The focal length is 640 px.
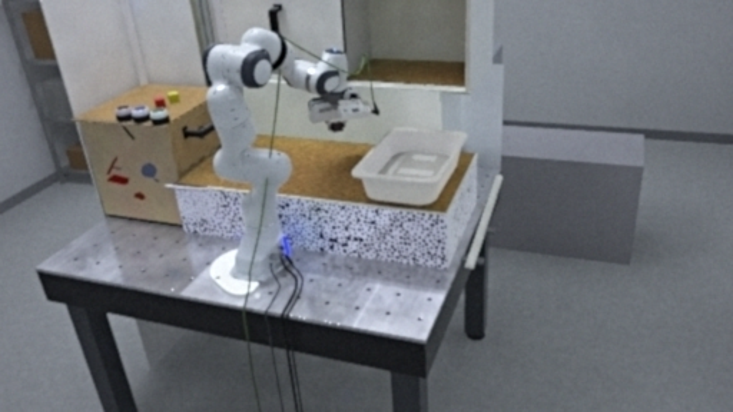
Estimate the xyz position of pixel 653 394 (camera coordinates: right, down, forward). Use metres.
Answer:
(1.167, 0.766, 2.617)

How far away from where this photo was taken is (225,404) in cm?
273.4

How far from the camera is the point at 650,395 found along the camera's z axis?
8.568 ft

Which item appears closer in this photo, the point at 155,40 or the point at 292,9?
the point at 292,9

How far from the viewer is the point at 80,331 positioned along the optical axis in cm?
236.4

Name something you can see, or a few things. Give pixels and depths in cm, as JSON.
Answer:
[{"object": "white plastic bin", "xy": [423, 162], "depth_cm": 222.8}]

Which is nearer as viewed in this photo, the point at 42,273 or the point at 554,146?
the point at 42,273

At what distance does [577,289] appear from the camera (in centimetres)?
327.2

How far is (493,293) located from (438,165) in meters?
1.303

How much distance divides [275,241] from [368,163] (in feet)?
1.295

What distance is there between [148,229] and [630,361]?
6.841 ft

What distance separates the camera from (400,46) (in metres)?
2.634

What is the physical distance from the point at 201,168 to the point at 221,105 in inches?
25.94

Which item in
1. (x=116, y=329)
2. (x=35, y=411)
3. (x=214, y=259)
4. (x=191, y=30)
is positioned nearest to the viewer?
(x=214, y=259)

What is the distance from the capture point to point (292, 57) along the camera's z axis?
6.348ft

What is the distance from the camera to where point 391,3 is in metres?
2.564

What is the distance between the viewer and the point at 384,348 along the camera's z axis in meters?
1.815

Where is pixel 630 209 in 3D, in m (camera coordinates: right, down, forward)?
(1.347, 0.018, 3.282)
